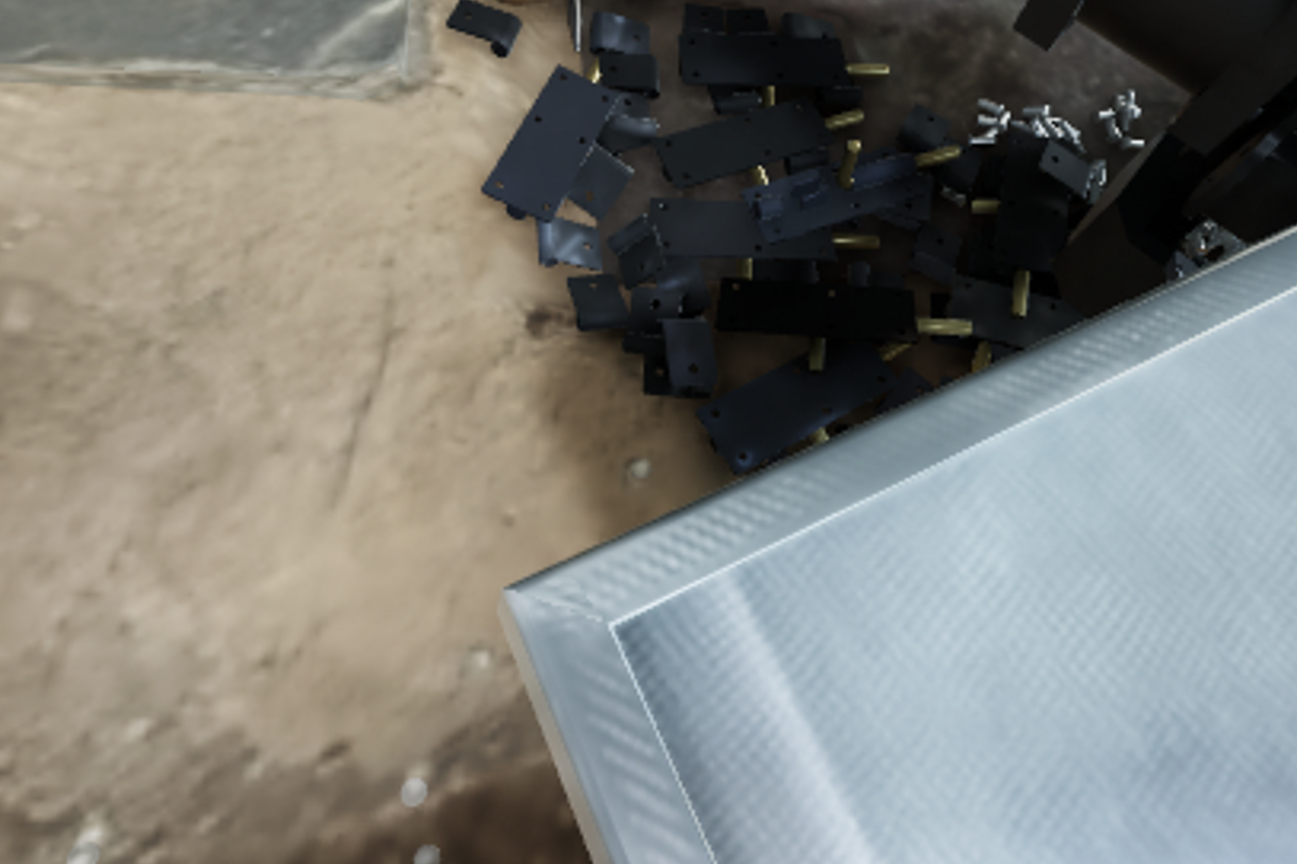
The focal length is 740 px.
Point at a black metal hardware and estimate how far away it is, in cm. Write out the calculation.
Position in the image: (868, 314)
Edge pixels: (713, 322), (917, 335)
Span in the image = sqrt((917 - 713)**2 + (335 - 322)**2) = 204 px
Physical span ~ 7.5 cm
Distance from the camera = focal length * physical span / span in the image = 740 * 7.5 / 204 = 27.2 cm
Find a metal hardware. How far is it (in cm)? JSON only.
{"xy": [804, 202], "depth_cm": 30.1}
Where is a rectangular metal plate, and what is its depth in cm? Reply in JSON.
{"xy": [791, 403], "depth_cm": 27.4}
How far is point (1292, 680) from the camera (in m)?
0.103
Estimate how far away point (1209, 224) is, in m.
0.344
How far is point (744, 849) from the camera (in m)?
0.089
